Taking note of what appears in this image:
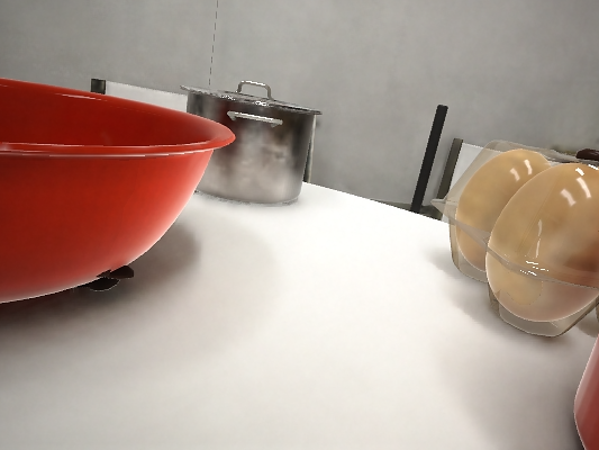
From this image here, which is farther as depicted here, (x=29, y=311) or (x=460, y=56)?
(x=460, y=56)

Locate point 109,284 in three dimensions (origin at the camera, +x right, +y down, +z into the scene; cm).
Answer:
(-6.3, 2.0, 13.4)

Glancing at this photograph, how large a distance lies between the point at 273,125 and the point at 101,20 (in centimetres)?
74.7

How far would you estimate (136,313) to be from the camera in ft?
0.427

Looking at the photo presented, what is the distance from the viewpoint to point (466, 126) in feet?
3.562

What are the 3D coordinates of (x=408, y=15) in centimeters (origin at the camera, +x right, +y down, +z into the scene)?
(25.8, -49.5, 94.6)

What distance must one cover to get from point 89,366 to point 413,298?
0.127m

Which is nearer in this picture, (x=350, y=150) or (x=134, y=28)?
(x=134, y=28)

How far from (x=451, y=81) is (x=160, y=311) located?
1.073 metres

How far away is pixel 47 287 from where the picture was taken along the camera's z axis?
0.367 ft

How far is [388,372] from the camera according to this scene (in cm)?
12.3

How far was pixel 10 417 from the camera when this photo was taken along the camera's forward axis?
0.283ft

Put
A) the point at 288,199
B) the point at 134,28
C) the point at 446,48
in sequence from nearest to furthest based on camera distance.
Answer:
the point at 288,199
the point at 134,28
the point at 446,48

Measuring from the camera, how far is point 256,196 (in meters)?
0.268

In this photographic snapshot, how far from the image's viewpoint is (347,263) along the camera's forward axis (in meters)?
0.201

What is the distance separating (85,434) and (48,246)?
44 millimetres

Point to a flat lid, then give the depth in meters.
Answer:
(206,91), 0.246 meters

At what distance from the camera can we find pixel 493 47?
102.7 cm
